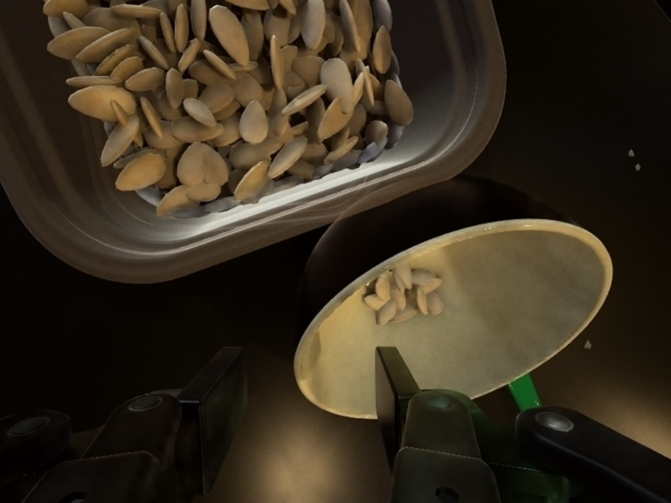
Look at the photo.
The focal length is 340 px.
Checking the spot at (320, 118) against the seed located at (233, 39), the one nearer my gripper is the spot at (320, 118).
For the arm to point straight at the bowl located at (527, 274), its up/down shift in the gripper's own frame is 3 cm up.
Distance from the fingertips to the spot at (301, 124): 9 cm.
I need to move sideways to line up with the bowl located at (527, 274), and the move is 9 cm right.
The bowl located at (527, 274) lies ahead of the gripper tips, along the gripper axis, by 3 cm.
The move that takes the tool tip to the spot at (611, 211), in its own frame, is 17 cm right, 6 cm up and 9 cm forward.
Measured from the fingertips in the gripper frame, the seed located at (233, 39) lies 3 cm left, 11 cm up and 1 cm forward.
